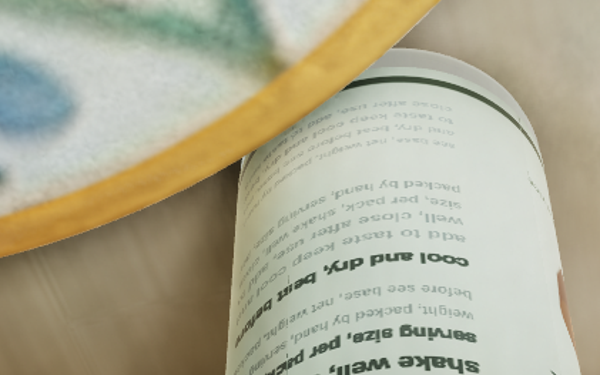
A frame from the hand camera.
By my estimate, the surface at column 329, row 270 is 18.6 centimeters from the camera.
In the comparison between the surface at column 120, row 160 and the surface at column 364, row 331, the closer to the camera is the surface at column 364, row 331.
The surface at column 335, row 318 and the surface at column 120, row 160 are 5.2 centimeters apart.
The estimated depth of the surface at column 335, row 318 from the camera is 17.9 centimeters.
Looking through the camera, the surface at column 516, row 166 is about 21.0 centimeters away.
